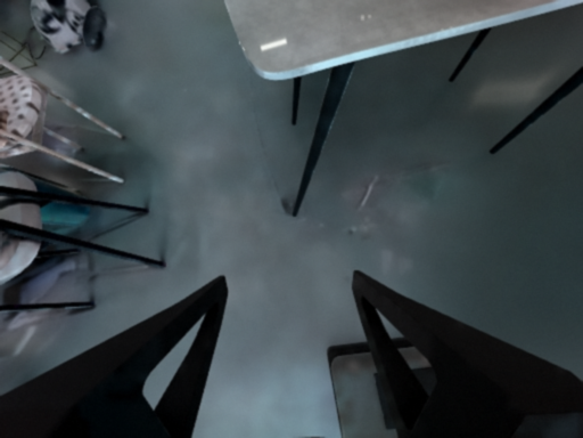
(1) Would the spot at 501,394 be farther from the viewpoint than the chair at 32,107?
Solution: No.
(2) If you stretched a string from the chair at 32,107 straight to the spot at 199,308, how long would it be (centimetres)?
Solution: Approx. 141.2 cm.
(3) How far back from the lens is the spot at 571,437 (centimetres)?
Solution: Approx. 3.7 cm.
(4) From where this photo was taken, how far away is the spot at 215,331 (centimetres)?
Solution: Approx. 9.5 cm.
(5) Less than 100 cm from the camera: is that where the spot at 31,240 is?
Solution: Yes.
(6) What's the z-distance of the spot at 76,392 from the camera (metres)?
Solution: Approx. 0.038 m.
